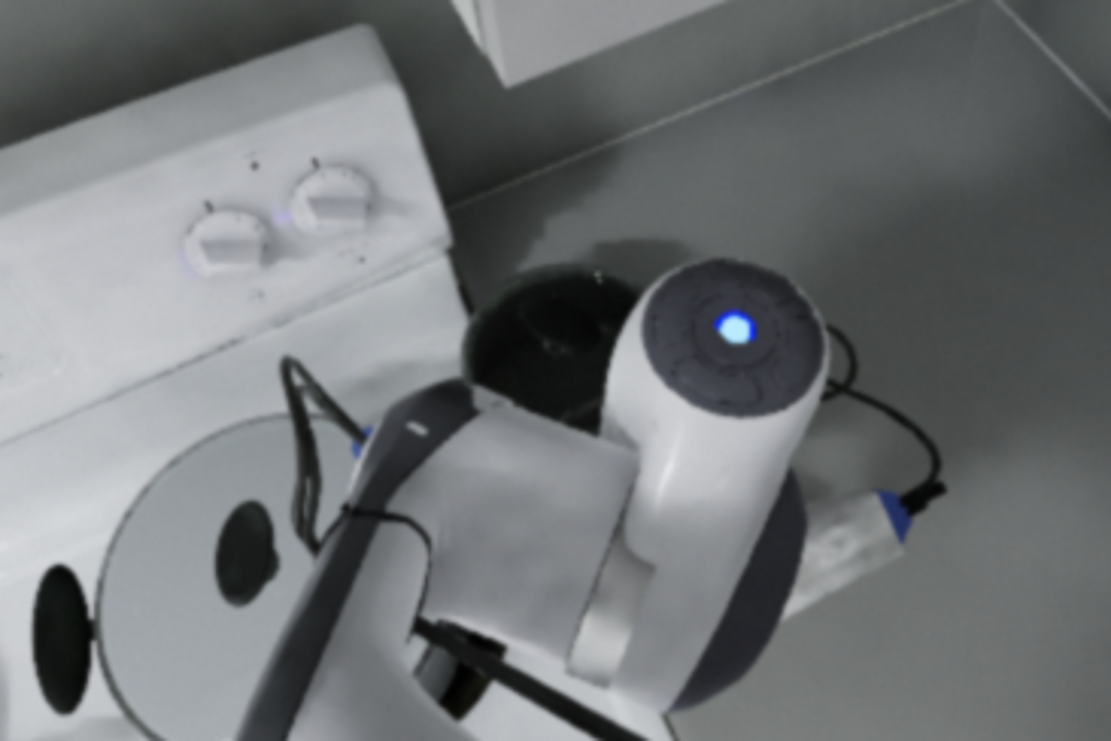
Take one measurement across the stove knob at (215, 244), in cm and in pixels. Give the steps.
Actual span ≈ 5.2 cm
Edge pixels: (185, 244), (270, 244)
Span in pixels = 270 - 185 = 85 px
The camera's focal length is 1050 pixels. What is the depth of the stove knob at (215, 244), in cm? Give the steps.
Distance = focal length * actual span / span in pixels = 1050 * 5.2 / 85 = 64.2 cm
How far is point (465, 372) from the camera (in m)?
0.76
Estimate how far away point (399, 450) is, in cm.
41.0
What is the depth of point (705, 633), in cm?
39.3
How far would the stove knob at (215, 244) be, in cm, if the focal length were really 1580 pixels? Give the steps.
Distance = focal length * actual span / span in pixels = 1580 * 5.2 / 85 = 96.7 cm
